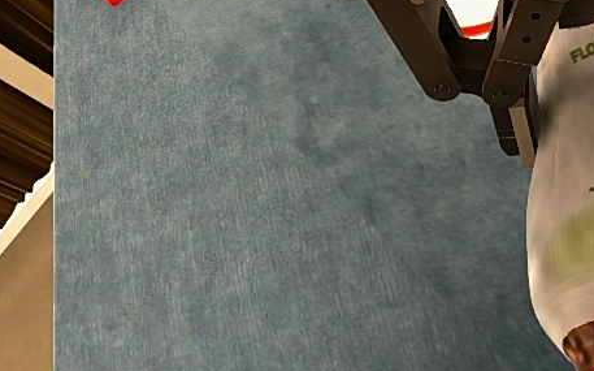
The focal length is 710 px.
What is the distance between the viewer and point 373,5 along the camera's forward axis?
0.207 metres

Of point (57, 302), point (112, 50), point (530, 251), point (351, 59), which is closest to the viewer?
point (530, 251)

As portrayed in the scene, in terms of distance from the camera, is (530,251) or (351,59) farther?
(351,59)

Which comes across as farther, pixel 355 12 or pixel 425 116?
pixel 355 12

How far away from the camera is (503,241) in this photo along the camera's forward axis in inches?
14.50

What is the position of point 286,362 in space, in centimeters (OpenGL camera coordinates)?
(-0.6, -9.8, -39.8)

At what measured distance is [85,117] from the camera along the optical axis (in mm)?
528

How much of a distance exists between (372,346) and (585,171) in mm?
203

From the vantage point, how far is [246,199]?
44.5 cm

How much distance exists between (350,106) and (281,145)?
50 millimetres

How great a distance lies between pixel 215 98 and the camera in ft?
1.583

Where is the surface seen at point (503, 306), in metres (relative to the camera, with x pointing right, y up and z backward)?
(0.105, -0.061, -0.358)

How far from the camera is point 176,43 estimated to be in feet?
1.688

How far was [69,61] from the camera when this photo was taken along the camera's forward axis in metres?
0.555

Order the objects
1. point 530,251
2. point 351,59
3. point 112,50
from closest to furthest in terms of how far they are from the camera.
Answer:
1. point 530,251
2. point 351,59
3. point 112,50

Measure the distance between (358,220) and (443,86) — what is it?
0.188m

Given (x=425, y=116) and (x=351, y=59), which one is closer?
(x=425, y=116)

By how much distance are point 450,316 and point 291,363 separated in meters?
0.092

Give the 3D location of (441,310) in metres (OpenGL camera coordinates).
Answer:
(0.075, -0.065, -0.371)

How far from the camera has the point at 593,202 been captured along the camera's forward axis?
195 mm

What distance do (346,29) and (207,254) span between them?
16.8cm

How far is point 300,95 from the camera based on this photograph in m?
0.453

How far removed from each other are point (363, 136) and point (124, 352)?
0.649ft
